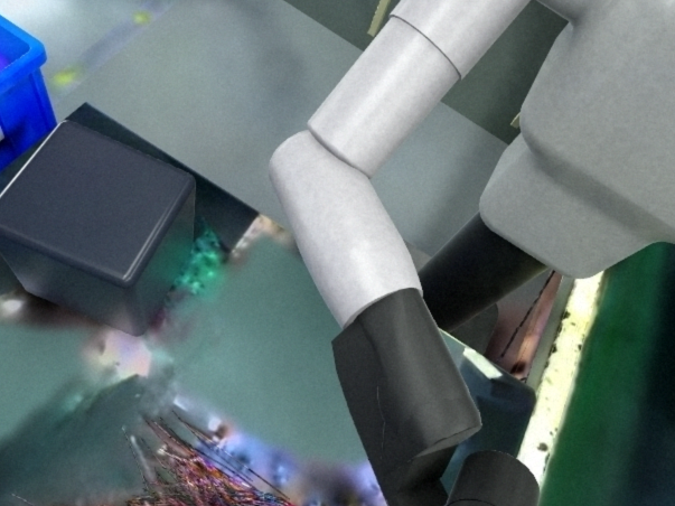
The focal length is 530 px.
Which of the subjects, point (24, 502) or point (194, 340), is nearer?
point (24, 502)

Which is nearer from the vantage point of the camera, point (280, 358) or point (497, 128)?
point (280, 358)

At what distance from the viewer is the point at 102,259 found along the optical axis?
517 mm

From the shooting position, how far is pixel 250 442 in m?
0.661

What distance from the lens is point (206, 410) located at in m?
0.663

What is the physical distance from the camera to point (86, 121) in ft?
2.590

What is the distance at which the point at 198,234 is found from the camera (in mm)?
760

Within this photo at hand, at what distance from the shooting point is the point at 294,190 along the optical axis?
479 millimetres

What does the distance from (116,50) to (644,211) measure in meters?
1.719

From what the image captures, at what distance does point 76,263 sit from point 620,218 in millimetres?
556

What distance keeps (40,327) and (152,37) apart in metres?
1.449

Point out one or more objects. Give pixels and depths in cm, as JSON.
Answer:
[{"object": "dark rounded box", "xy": [83, 236], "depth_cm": 52.1}]

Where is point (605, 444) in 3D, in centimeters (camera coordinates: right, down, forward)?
(39.6, 28.4, 79.0)

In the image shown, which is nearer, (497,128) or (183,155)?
(183,155)

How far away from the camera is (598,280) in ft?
2.991

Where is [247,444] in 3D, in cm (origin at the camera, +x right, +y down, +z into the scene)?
(-11.1, 23.8, 65.9)

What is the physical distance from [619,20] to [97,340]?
64.7 centimetres

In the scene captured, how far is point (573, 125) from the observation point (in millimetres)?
491
